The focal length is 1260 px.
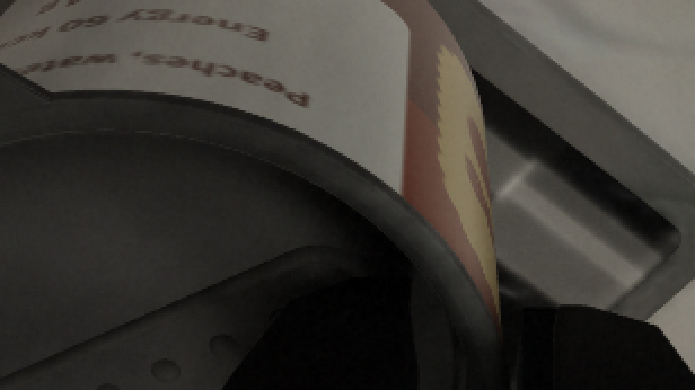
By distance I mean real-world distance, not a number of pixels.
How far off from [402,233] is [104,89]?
2.6cm

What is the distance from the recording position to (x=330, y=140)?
10.3 centimetres

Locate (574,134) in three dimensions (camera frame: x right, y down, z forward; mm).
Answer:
(40, -11, 218)

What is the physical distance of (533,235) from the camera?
229mm

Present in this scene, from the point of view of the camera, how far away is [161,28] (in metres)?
0.113

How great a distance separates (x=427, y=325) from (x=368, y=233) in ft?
0.038

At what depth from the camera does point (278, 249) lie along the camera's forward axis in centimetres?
11.5

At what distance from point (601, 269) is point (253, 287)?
0.417ft

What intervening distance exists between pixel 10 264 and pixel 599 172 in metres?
0.129

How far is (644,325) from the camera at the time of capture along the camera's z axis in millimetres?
108

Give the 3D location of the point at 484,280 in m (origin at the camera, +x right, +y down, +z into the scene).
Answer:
(0.012, 0.008, 0.113)

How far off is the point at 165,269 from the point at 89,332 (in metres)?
0.011

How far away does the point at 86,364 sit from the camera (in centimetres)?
12.3

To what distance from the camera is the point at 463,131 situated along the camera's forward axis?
0.133m

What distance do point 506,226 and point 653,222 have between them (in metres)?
0.027

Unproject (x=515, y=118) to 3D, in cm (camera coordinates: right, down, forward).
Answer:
(2.9, -1.3, 21.8)

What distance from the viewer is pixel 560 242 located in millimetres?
229

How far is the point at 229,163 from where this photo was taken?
4.38 inches
